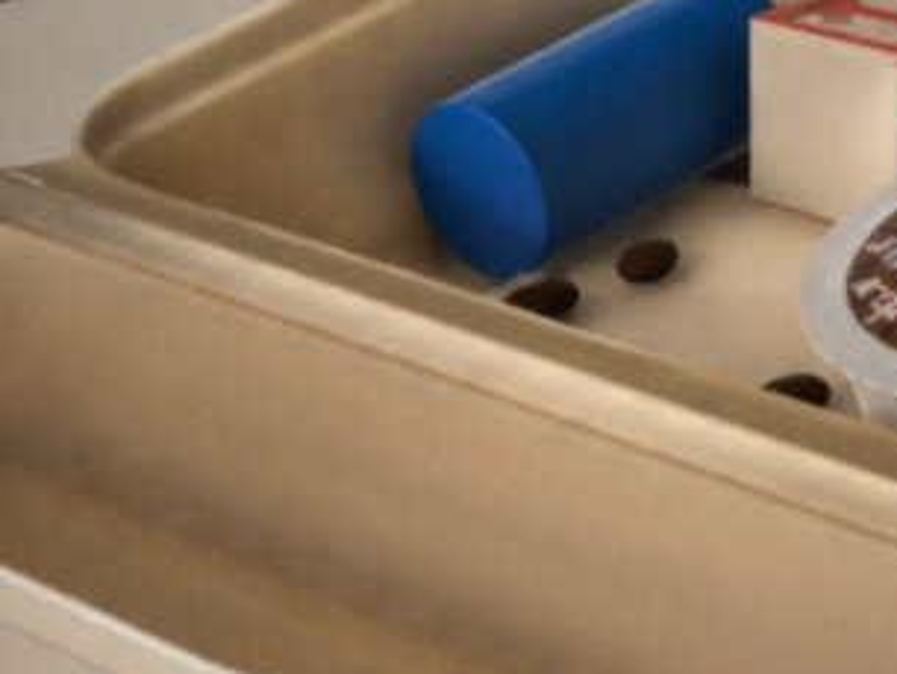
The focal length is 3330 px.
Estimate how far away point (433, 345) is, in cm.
39.7
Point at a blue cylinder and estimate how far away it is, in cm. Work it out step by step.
Pixel: (495, 157)
Opposite edges: (562, 38), (649, 205)
Apparent size = sqrt((649 - 562)**2 + (205 - 38)**2) = 188 px
Actual size ~ 2.9 cm
Distance from the camera = focal length * actual size / apparent size = 3330 * 2.9 / 188 = 51.4 cm
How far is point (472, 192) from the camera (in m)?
0.505
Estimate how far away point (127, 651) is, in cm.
23.1
